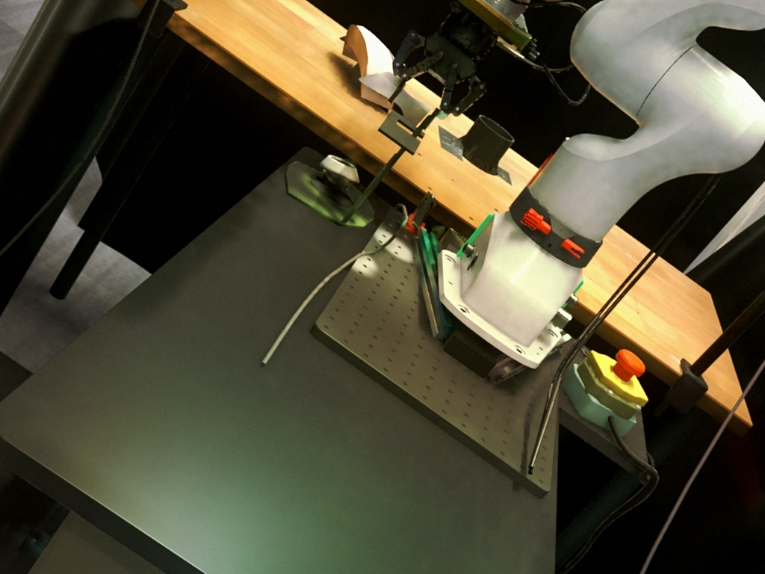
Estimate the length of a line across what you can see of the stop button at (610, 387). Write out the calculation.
True size ≈ 10.4 cm
Opposite edges: (571, 366), (644, 405)
Size in the image = √((644 − 571)² + (405 − 366)²) = 83 px
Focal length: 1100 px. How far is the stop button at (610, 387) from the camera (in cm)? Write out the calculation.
Distance from the camera = focal length × true size ÷ size in the image = 1100 × 10.4 ÷ 83 = 137.8 cm
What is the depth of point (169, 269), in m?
1.074
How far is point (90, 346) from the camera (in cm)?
89.9
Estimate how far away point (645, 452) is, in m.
1.434
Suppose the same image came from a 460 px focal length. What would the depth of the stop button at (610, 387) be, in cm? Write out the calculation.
Distance from the camera = focal length × true size ÷ size in the image = 460 × 10.4 ÷ 83 = 57.6 cm
